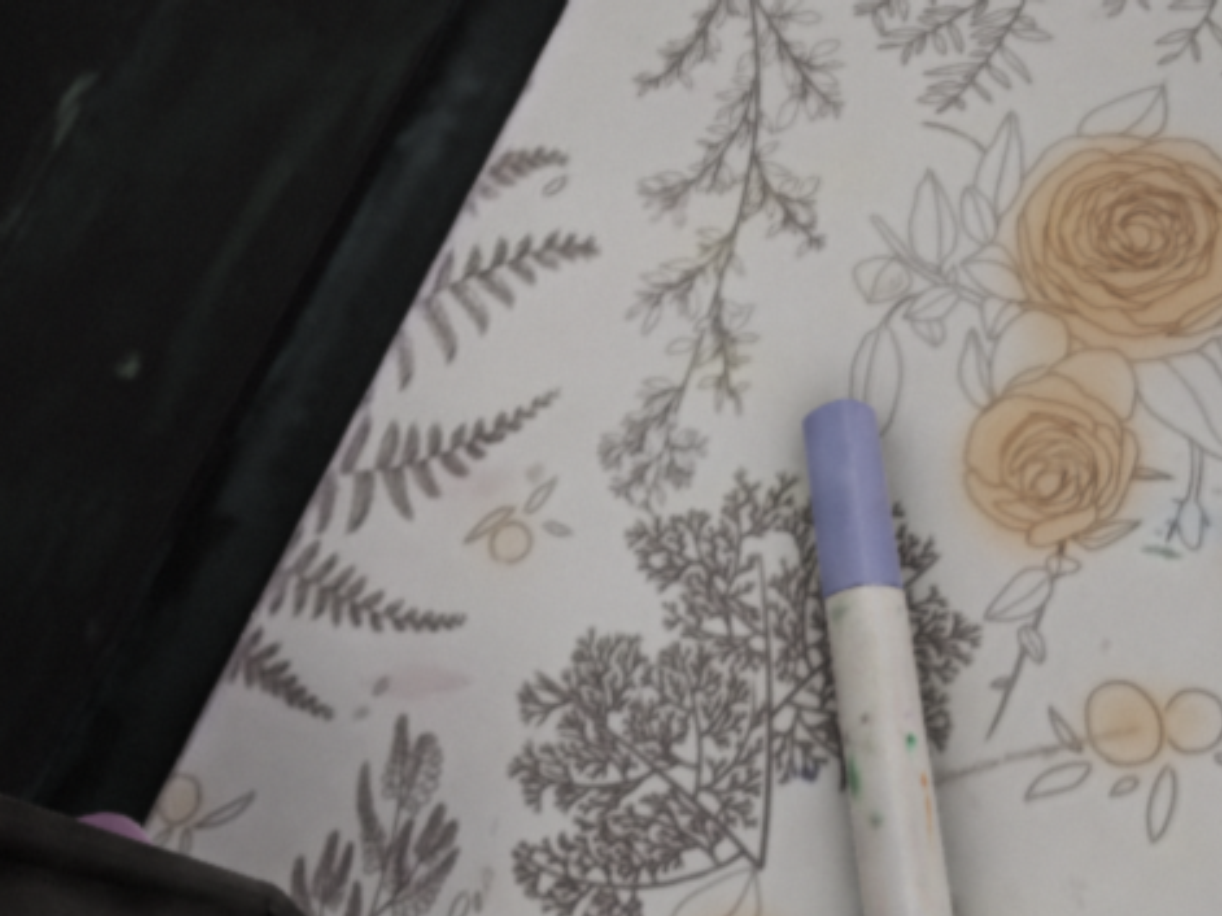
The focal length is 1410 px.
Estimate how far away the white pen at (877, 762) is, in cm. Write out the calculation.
Physical span ~ 1.2 cm
Opposite edges: (845, 767), (928, 756)
Span in the image = sqrt((928 - 845)**2 + (767 - 756)**2) = 84 px
Distance from the camera = focal length * physical span / span in the image = 1410 * 1.2 / 84 = 20.1 cm
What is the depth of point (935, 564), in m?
0.227
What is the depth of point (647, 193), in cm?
25.7
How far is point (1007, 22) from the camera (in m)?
0.250
